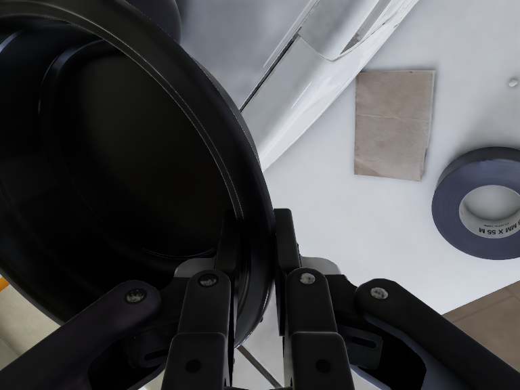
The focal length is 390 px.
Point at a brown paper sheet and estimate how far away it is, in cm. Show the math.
Location: (395, 152)
Endpoints: (386, 178), (395, 70)
Span in pixels = √((395 − 386)² + (178 − 70)²) = 108 px
True span ≈ 16.5 cm
Distance from the camera = focal length × true span / span in pixels = 390 × 16.5 / 108 = 59.6 cm
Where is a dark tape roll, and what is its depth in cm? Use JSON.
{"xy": [505, 168], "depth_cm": 49.3}
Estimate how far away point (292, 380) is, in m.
0.079
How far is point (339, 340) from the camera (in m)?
0.084
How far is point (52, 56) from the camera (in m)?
0.184
